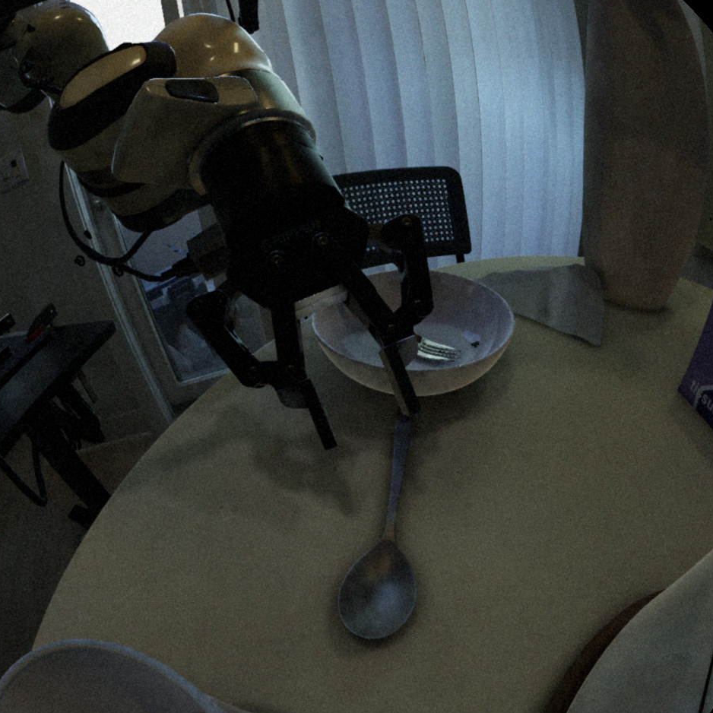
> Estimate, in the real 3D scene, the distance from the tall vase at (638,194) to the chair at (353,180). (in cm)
67.6
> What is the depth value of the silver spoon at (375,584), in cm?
17.3
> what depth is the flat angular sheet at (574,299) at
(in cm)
38.4
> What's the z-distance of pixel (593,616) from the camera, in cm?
13.7
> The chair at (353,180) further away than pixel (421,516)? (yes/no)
Yes
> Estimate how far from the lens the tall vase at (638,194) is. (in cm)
31.0
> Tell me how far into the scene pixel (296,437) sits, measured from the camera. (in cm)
27.1
